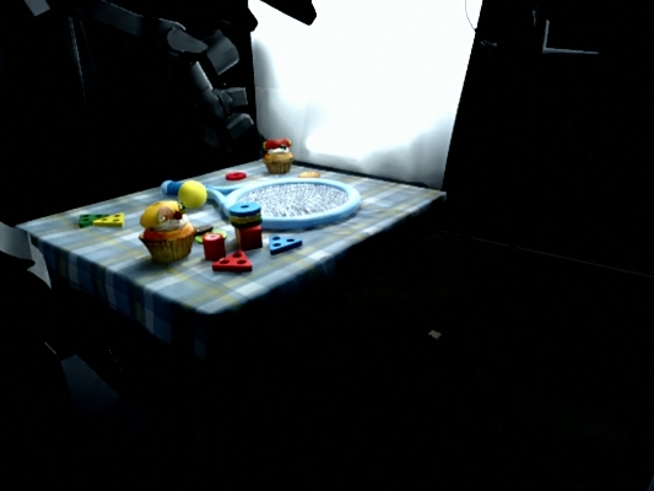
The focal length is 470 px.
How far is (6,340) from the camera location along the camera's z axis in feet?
0.945

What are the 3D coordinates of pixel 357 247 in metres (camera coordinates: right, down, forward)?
(0.043, 0.003, 0.654)

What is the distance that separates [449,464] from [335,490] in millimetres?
318

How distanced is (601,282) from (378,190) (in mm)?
1620

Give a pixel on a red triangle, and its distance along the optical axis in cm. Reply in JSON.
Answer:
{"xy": [241, 262], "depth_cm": 59.1}

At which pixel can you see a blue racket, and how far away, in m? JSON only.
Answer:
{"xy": [309, 184], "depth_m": 0.886}

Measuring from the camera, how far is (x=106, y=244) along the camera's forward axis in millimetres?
681

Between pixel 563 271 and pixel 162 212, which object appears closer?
pixel 162 212

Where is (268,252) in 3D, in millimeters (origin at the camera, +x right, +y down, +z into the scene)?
(-79, 9, 632)

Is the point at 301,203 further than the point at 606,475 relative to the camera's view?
No

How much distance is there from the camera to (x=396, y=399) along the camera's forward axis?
56.32 inches

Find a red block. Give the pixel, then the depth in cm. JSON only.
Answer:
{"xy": [246, 235], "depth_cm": 63.0}

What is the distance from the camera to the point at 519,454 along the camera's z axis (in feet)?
4.021

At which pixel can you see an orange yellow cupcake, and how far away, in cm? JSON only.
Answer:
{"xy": [165, 232], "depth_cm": 59.6}

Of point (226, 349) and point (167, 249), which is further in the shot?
point (167, 249)

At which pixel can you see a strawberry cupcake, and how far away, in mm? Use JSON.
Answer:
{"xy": [273, 161], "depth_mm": 980}

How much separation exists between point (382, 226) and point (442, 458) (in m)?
0.812

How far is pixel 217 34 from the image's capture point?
87.1 centimetres

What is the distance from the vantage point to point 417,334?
1.681m

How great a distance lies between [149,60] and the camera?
4.035 ft

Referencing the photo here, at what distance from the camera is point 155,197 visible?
89.2 cm

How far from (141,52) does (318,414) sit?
1109mm
